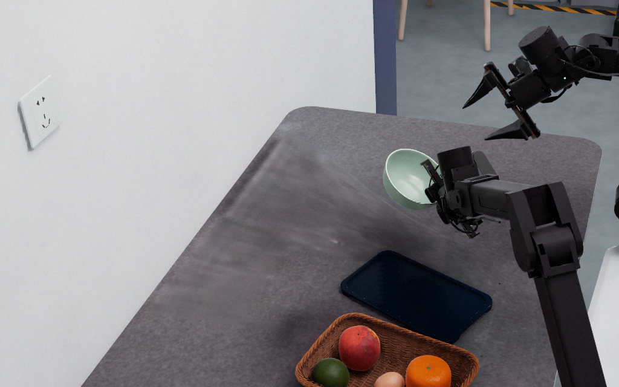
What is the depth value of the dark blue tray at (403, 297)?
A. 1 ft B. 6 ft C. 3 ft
B
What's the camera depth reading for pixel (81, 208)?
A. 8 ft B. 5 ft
B
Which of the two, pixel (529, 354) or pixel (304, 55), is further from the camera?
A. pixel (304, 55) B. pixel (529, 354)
A
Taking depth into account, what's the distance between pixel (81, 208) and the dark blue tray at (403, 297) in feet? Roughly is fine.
2 ft
